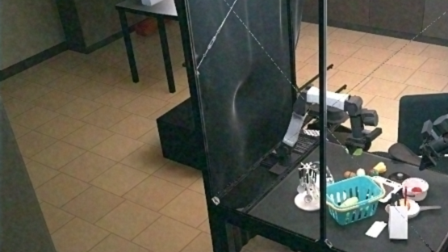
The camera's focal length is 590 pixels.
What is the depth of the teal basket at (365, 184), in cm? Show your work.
Actual size ≈ 25.3 cm
Edge pixels: (328, 207), (384, 188)
Size in pixels = sqrt((384 - 328)^2 + (207 - 188)^2) = 59 px
Distance = focal length * actual size / size in pixels = 590 * 25.3 / 59 = 253.0 cm
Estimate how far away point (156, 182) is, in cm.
429.2
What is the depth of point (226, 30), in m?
2.520
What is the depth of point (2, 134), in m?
2.867
